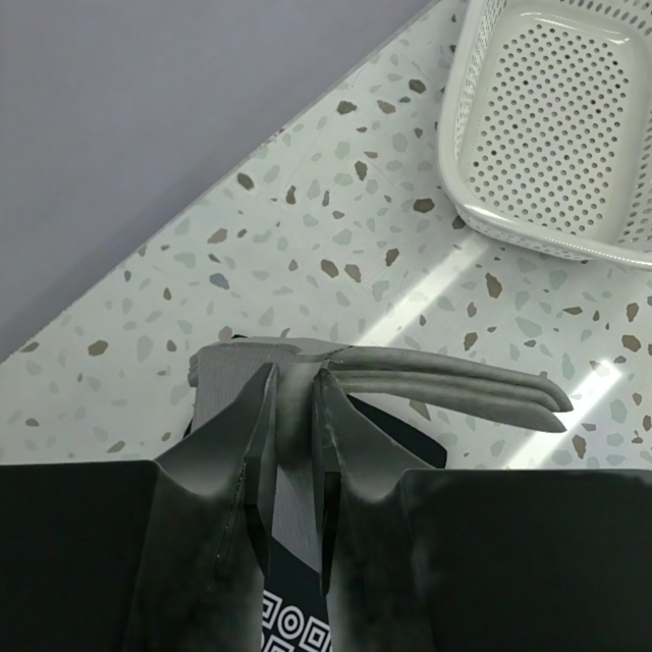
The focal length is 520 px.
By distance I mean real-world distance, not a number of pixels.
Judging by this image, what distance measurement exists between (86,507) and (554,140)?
588mm

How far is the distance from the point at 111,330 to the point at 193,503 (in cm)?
46.5

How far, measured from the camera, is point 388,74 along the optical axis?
0.53m

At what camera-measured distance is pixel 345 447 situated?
0.09m

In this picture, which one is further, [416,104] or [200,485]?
[416,104]

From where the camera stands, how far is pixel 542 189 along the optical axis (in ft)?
1.68

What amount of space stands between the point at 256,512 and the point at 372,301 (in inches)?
16.22

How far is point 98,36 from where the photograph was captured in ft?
0.97

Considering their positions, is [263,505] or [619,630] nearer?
[619,630]

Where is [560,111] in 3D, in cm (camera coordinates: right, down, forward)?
(24.0, -22.0, 52.9)

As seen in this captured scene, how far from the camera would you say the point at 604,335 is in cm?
48.8

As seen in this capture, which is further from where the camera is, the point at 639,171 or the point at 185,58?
the point at 639,171

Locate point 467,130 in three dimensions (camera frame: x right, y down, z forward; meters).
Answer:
(0.141, -0.195, 0.517)

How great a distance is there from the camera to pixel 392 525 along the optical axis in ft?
0.13

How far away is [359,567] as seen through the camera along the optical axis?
0.06 metres

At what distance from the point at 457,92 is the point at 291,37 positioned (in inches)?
5.77

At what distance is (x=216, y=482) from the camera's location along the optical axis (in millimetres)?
66

